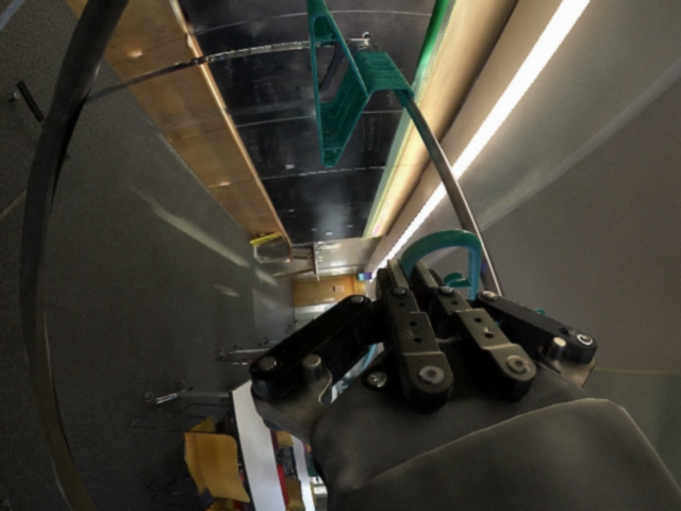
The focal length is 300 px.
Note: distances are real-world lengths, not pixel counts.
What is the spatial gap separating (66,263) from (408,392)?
1765 millimetres

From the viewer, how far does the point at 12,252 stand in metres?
0.72

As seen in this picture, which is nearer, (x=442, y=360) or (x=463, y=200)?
(x=442, y=360)

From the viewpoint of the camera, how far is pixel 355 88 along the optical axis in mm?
684

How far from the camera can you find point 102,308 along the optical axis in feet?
4.44

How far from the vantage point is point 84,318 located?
1.18 m

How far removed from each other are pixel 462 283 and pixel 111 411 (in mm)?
1962

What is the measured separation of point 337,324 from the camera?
10.2cm

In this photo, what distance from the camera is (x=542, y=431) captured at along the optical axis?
0.03m

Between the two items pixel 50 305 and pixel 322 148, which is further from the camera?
pixel 50 305

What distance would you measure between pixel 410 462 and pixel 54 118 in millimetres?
64

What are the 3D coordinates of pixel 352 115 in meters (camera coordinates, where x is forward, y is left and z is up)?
(0.687, -0.030, 0.349)

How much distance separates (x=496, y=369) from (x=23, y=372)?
1595mm

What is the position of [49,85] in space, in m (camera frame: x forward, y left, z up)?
(0.824, 1.509, 0.880)

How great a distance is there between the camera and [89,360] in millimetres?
1153

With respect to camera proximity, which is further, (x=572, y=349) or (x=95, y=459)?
(x=95, y=459)

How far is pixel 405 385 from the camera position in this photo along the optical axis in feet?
0.22
